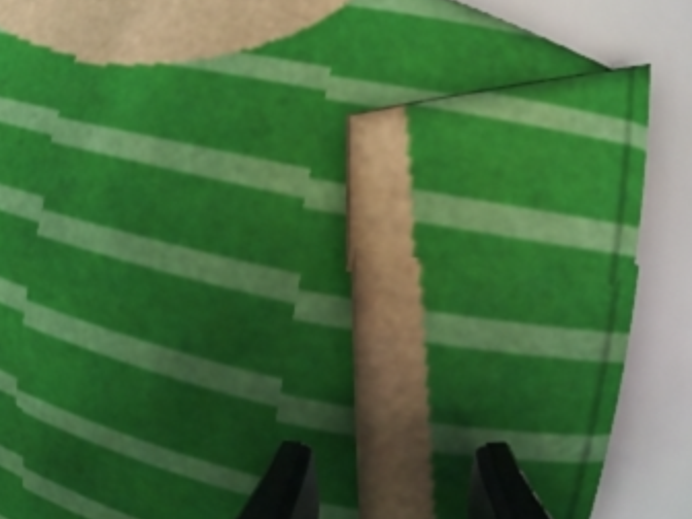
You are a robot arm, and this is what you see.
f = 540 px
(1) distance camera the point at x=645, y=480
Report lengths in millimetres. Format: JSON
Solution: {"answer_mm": 125}
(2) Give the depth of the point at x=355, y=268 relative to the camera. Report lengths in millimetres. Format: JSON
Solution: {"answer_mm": 122}
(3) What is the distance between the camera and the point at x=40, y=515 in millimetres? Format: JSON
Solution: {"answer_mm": 136}
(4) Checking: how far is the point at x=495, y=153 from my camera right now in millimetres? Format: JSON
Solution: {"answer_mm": 119}
